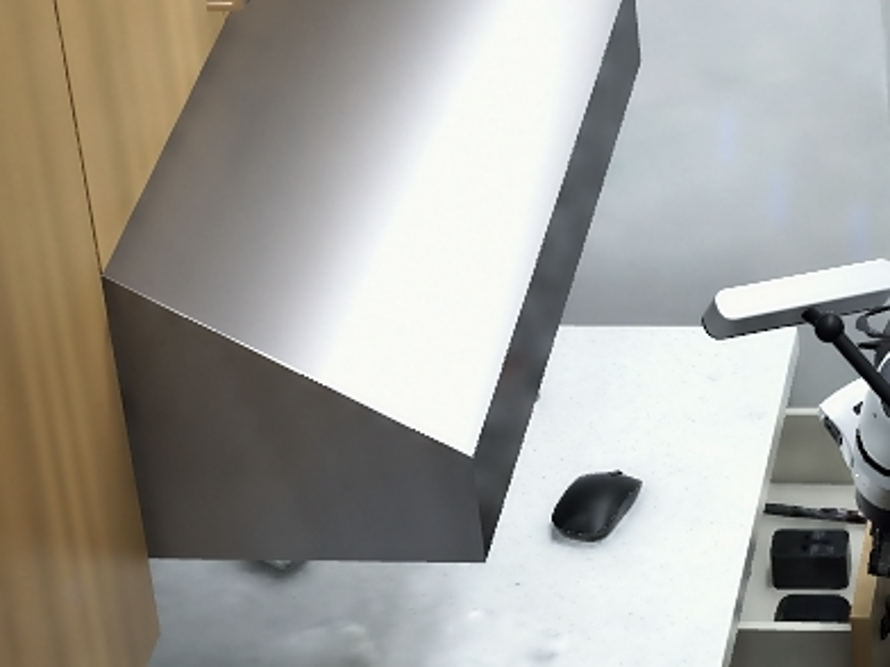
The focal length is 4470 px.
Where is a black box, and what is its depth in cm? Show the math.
Pixel: (809, 566)
Edge pixels: (770, 559), (851, 559)
Size in pixels = 851 − 770 = 81 px
Physical size ≈ 7.9 cm
Depth = focal length × physical size / size in pixels = 4470 × 7.9 / 81 = 436.0 cm
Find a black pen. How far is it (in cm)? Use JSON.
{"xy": [798, 513], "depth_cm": 449.5}
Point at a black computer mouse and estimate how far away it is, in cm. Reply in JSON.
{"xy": [598, 504], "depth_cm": 420.8}
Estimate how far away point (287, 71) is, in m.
3.409
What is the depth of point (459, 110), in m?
3.481
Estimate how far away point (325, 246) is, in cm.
325.4
